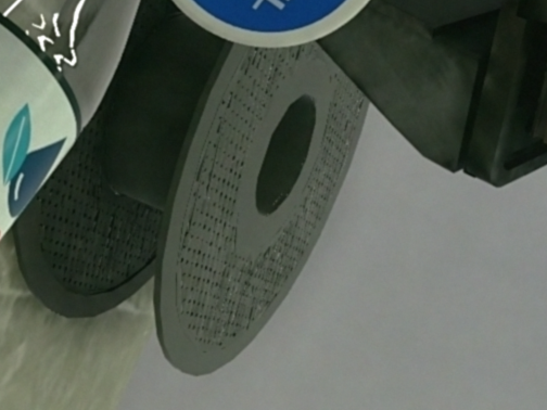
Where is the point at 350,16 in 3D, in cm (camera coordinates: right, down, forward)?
(0.9, -2.3, 14.0)

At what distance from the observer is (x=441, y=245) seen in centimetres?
59.8

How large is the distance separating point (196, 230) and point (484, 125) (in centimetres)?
23.5

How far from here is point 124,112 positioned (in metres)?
0.456

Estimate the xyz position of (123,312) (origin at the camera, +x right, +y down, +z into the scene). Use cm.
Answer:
(-7.3, 5.3, 55.1)

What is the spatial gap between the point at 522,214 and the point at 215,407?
18.9 cm

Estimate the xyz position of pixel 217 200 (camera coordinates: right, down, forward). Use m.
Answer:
(-0.021, -0.002, 0.422)

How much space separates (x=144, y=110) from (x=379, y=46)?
262 millimetres

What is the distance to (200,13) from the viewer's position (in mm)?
141

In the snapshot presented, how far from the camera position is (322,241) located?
1.996 ft

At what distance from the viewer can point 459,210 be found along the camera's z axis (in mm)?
602

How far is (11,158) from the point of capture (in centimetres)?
29.1

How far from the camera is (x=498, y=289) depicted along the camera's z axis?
588mm

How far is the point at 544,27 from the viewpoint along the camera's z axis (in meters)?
0.186

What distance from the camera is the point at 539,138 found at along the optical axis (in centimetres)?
19.8
